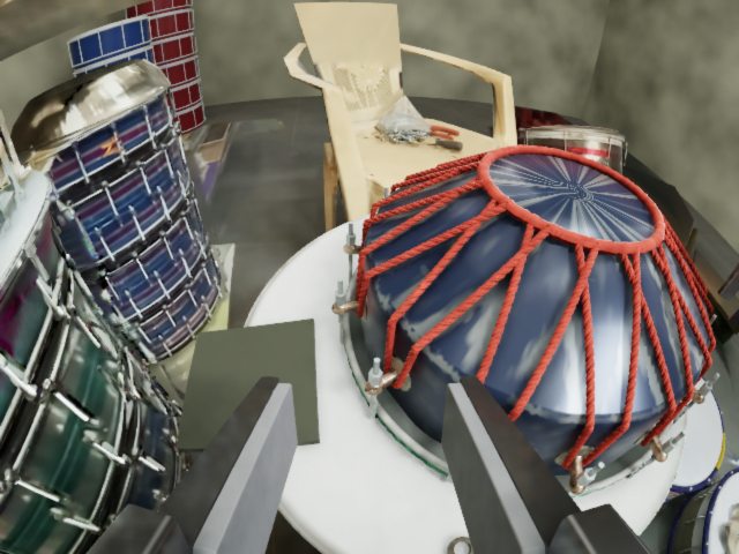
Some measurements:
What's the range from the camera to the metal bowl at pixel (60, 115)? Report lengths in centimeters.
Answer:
40.0 cm
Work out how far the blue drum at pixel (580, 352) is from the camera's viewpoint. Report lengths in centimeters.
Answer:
19.4 cm
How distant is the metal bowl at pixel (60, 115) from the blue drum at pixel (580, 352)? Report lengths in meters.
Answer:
0.785 m
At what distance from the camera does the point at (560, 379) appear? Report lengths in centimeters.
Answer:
19.1 cm
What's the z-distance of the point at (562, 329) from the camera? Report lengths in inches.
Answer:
7.6 in
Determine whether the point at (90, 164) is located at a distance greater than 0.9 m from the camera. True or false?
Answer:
false
